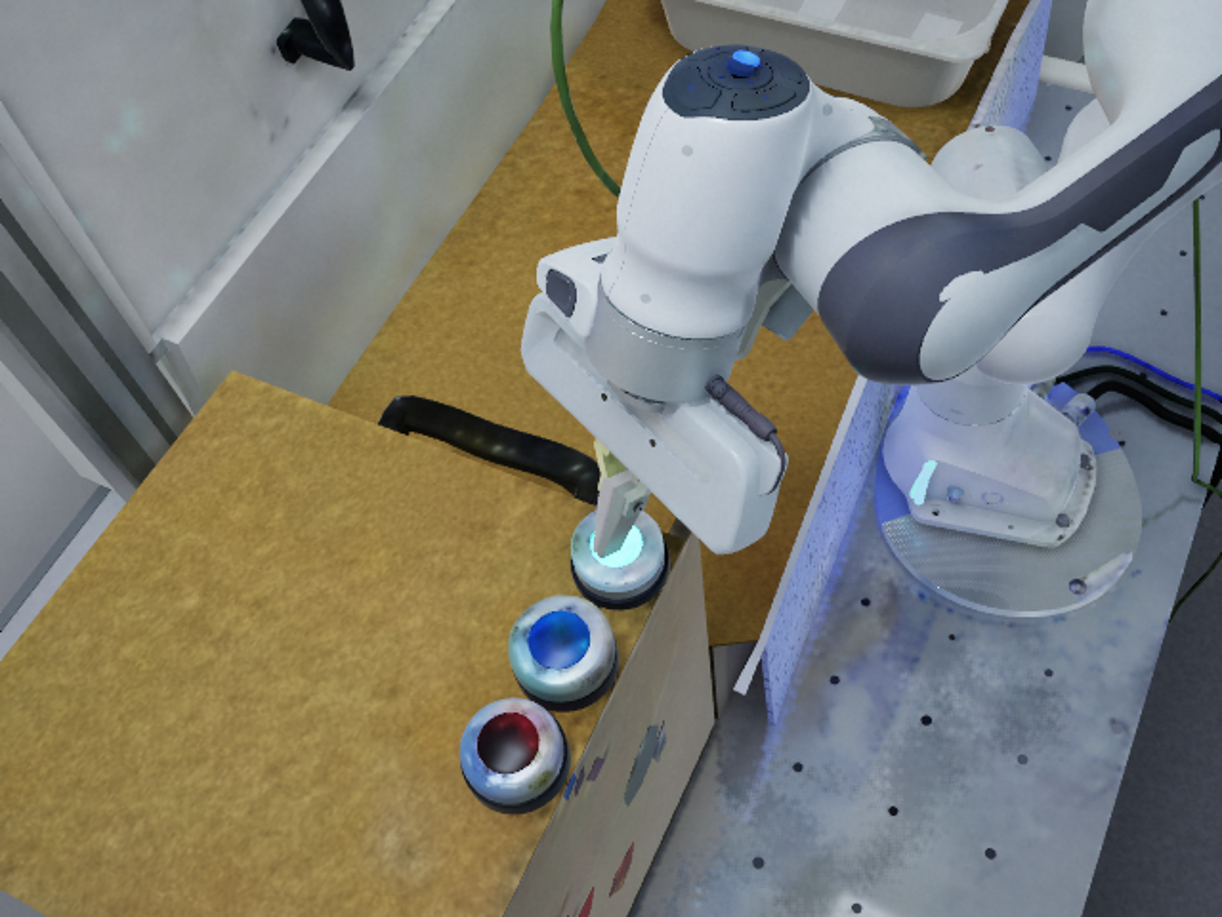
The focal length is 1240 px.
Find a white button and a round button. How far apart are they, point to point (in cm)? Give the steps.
White button: pixel (524, 791), depth ≈ 76.3 cm
Round button: pixel (547, 640), depth ≈ 80.5 cm
Offset across the image ≈ 8.8 cm
Depth offset = 80.5 − 76.3 = 4.2 cm
Total distance = √(offset across the image² + depth offset²) = √(8.8² + 4.2²) = 9.8 cm
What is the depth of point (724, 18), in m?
1.396
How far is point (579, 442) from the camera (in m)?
1.199
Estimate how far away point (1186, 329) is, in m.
1.438
